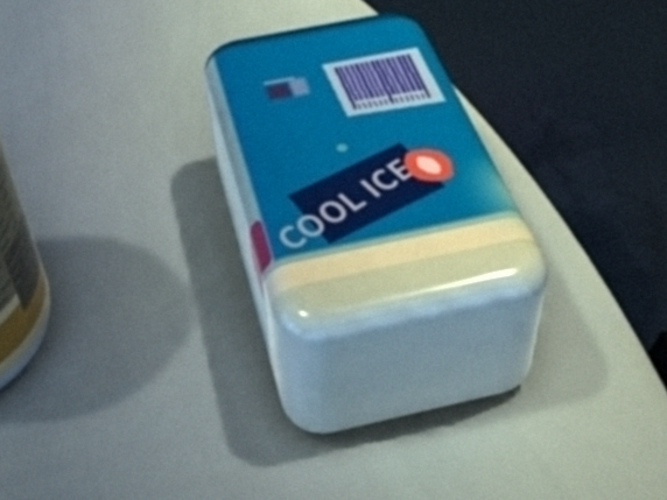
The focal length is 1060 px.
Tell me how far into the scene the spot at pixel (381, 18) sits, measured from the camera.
About 272 mm.
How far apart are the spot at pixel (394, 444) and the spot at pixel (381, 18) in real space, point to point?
That's roughly 109 mm.
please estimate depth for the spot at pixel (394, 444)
235 mm or so.
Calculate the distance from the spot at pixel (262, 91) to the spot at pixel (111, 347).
Roughly 71 mm in a straight line.
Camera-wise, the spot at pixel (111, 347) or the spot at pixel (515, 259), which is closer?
The spot at pixel (515, 259) is the nearer one.
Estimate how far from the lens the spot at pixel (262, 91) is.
Looks like 253 mm.
